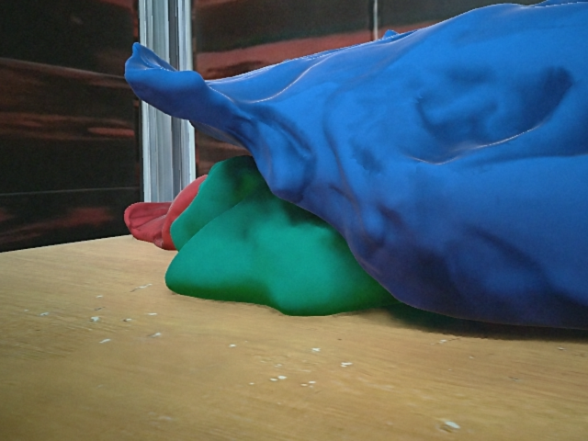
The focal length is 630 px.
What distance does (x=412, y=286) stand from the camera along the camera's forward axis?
0.738 ft

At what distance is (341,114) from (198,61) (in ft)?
1.528

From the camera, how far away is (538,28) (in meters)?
0.220

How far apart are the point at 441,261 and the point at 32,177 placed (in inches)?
17.47

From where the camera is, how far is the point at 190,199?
1.349 ft

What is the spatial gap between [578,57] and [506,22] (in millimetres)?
36

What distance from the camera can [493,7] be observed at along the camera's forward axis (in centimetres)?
25.1

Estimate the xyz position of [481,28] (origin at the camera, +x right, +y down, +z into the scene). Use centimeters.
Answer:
(7.1, -7.2, 23.7)

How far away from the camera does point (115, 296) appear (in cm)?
29.7

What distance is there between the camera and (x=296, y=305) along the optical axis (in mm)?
255

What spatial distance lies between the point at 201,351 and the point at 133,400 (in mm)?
44

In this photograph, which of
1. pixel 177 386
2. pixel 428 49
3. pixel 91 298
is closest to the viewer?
pixel 177 386

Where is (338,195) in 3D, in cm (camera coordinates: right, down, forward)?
(1.6, -0.9, 23.1)

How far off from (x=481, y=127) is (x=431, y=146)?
0.069ft

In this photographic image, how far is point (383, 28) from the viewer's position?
0.539 m

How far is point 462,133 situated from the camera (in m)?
0.217

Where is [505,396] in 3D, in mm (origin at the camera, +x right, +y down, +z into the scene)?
(58, 48, 173)

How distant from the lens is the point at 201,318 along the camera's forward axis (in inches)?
10.12

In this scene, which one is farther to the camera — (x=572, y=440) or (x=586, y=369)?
(x=586, y=369)

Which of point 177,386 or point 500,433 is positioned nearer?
point 500,433

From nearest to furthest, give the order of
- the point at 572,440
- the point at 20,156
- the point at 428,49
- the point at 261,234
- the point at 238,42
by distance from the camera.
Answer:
the point at 572,440, the point at 428,49, the point at 261,234, the point at 20,156, the point at 238,42

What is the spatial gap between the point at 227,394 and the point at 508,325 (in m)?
0.124

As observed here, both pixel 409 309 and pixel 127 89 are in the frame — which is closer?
pixel 409 309
